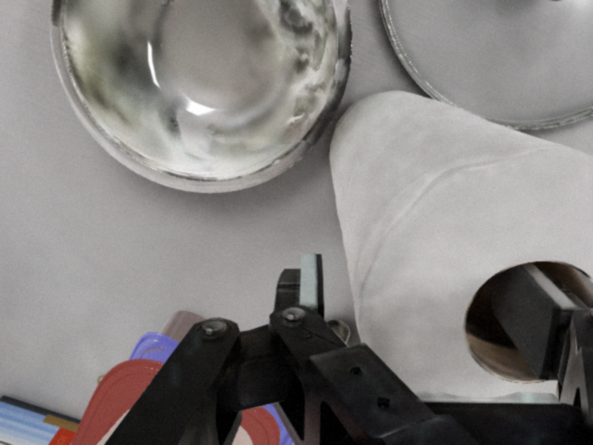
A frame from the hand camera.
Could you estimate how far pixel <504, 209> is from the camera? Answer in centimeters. 13.8 cm
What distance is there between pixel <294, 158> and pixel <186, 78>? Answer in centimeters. 12.8 cm
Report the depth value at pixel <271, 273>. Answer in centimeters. 45.4 cm
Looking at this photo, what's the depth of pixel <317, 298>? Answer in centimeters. 12.8 cm
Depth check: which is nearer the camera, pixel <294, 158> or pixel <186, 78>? Pixel <294, 158>
